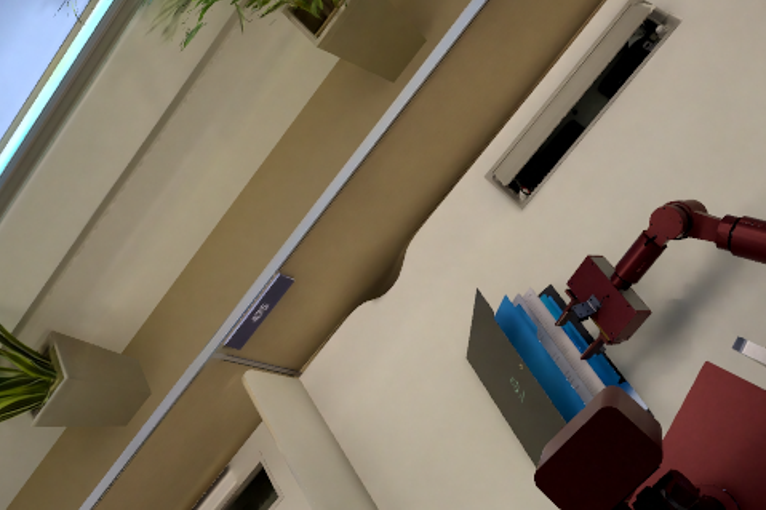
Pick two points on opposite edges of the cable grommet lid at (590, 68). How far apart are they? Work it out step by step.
True size ≈ 47.0 cm
Edges: (499, 180), (645, 3)
Size in the image = √((645 - 499)² + (180 - 3)²) = 229 px
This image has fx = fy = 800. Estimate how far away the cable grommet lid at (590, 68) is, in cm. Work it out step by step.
Distance = focal length · true size / size in the image = 800 · 47.0 / 229 = 164.2 cm
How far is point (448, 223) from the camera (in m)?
1.86
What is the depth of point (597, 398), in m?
0.77
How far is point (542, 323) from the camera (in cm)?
154.6
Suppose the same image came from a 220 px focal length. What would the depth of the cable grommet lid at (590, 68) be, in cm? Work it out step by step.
Distance = focal length · true size / size in the image = 220 · 47.0 / 229 = 45.2 cm
